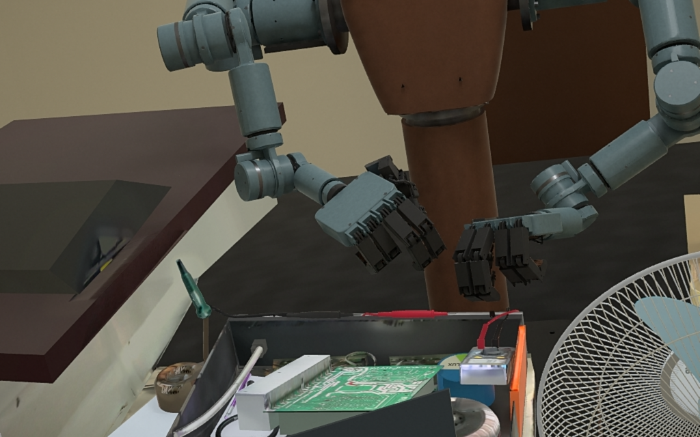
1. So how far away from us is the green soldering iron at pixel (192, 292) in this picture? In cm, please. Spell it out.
One hundred fifty-five centimetres
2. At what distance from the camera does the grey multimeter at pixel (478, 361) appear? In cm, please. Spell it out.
One hundred thirty-six centimetres
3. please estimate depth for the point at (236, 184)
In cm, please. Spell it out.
One hundred sixty-two centimetres
